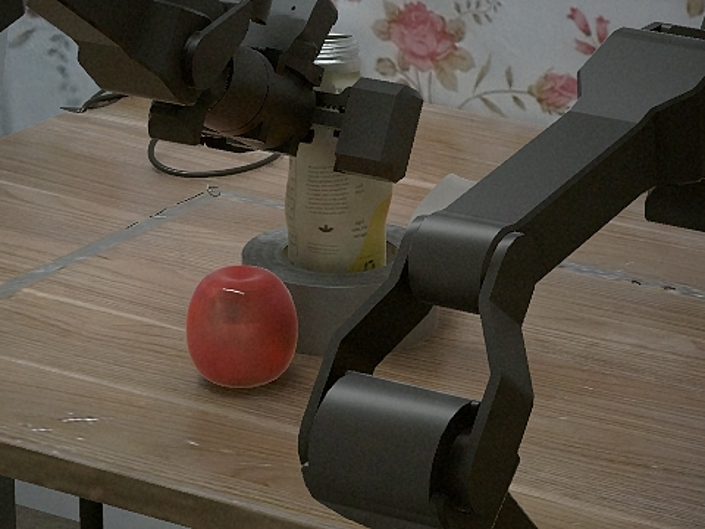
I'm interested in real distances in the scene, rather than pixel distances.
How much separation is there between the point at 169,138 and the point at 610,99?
683mm

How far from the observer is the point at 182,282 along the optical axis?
2.575 meters

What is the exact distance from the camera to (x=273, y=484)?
7.362 ft

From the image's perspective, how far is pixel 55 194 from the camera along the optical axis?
2.754 m

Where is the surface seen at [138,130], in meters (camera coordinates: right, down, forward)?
(-0.168, -0.106, 2.901)

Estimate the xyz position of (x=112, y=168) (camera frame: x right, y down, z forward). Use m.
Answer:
(-0.183, -0.073, 2.812)

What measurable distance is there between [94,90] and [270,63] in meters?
0.804

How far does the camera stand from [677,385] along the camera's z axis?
2393 mm

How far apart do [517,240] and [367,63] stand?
57.66 inches

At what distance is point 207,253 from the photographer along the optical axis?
263.2 cm

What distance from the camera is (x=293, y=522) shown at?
2.195 metres

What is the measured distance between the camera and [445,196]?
8.798ft

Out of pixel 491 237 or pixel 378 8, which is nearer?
pixel 491 237

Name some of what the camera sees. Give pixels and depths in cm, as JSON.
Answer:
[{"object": "red apple", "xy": [237, 328], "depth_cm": 235.8}]

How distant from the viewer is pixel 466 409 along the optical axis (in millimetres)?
1515

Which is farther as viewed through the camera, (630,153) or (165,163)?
(165,163)

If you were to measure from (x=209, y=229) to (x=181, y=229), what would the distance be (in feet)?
0.066

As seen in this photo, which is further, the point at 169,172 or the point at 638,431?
the point at 169,172
